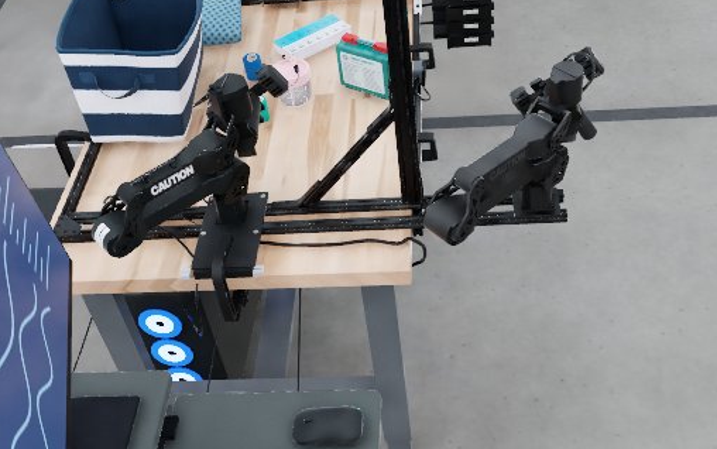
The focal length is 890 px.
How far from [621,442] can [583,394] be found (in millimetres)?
172

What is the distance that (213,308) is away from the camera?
2288 millimetres

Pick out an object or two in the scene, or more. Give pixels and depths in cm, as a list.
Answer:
- computer mouse (309,431): 134.5 cm

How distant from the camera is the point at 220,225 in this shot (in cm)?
179.3

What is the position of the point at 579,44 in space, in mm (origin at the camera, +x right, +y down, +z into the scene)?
(905, -737, 3644)

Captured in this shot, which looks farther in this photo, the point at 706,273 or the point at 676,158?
the point at 676,158

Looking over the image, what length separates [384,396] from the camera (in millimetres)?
2126

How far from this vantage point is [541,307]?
2660mm

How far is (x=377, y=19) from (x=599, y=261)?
104.9 cm

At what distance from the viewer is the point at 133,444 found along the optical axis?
1.298 meters

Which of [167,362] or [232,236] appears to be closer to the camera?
[232,236]

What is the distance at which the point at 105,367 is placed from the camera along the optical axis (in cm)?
267.0

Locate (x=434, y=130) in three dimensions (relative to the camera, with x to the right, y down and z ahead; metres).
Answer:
(0.284, -0.352, 3.335)

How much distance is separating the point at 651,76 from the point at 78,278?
2471mm

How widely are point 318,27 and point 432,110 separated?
1.205m

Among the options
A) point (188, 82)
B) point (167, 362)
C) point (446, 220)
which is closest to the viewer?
point (446, 220)

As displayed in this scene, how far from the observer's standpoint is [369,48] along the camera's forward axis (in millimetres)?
2027

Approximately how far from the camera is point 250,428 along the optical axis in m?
1.389
